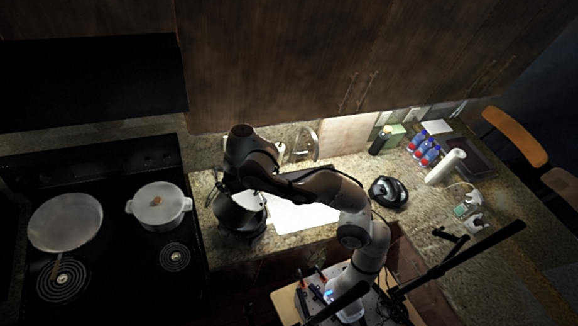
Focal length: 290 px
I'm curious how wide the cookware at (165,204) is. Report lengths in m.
0.24
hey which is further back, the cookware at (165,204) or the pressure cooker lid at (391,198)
pressure cooker lid
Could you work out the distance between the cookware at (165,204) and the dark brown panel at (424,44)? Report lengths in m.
1.24
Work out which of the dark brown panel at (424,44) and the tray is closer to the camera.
dark brown panel
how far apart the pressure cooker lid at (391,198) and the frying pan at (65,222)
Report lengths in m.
1.76
